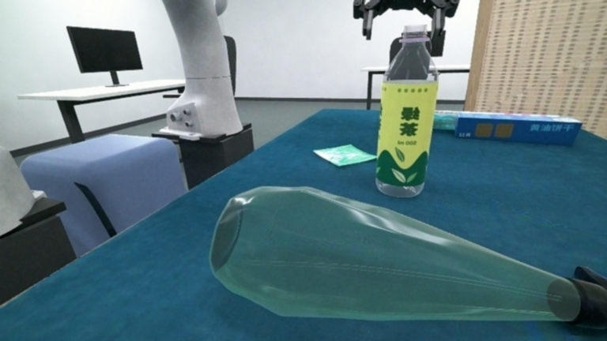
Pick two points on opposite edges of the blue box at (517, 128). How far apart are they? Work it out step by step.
Physical span ≈ 6.1 cm
Endpoints: (517, 142), (519, 115)
Apparent span = √((519 - 517)² + (142 - 115)²) = 27 px
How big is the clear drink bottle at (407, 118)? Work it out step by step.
Physical span ≈ 21.0 cm
Endpoints: (402, 197), (414, 24)
Apparent span = √((414 - 402)² + (197 - 24)²) = 173 px
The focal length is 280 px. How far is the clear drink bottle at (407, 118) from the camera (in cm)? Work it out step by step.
Depth = focal length × physical span / apparent span = 280 × 21.0 / 173 = 34.0 cm
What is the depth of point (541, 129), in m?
0.564
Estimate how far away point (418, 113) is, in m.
0.333
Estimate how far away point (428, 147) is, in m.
0.361
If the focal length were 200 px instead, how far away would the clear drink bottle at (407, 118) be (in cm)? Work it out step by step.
Depth = focal length × physical span / apparent span = 200 × 21.0 / 173 = 24.3 cm
